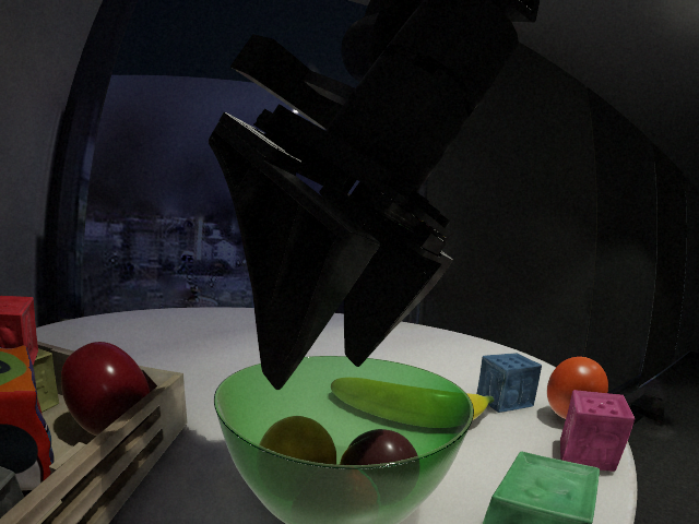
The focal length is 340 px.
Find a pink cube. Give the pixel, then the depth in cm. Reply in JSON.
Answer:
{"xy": [602, 437], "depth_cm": 20.1}

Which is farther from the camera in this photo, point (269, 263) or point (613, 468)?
point (613, 468)

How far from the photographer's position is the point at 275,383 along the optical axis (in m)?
0.14

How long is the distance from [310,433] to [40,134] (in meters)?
1.16

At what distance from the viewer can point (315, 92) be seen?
204 millimetres

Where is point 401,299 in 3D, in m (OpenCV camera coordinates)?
(0.030, 0.022, 0.194)

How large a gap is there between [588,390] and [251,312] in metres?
0.74

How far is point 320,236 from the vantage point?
0.424 ft

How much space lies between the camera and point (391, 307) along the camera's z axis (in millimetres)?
196

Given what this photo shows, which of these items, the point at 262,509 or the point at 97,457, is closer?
the point at 97,457

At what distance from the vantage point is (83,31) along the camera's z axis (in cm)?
75.9

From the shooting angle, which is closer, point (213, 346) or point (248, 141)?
point (248, 141)

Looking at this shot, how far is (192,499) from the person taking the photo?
173mm

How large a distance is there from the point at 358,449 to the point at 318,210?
156 millimetres

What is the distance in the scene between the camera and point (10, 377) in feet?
0.41

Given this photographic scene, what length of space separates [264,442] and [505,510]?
0.479ft

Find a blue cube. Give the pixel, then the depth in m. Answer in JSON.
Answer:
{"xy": [519, 391], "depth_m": 0.341}

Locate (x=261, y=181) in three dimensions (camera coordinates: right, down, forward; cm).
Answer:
(-3.7, -3.4, 13.9)

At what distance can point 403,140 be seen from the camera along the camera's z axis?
5.59 inches
